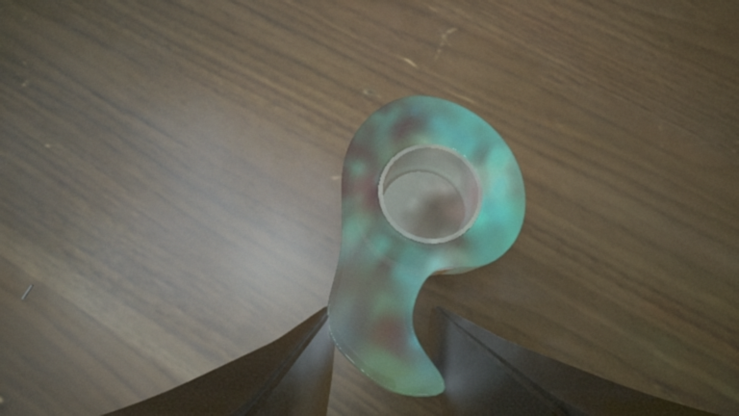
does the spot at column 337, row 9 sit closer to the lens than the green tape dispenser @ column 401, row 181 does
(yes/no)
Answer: no
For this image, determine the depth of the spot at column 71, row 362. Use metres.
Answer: 0.147 m
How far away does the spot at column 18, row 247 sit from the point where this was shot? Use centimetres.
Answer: 15.5 cm
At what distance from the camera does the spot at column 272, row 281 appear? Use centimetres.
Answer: 15.2 cm
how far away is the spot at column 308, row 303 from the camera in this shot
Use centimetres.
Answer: 15.1 cm
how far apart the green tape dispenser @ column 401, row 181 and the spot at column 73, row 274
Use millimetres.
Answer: 144 mm
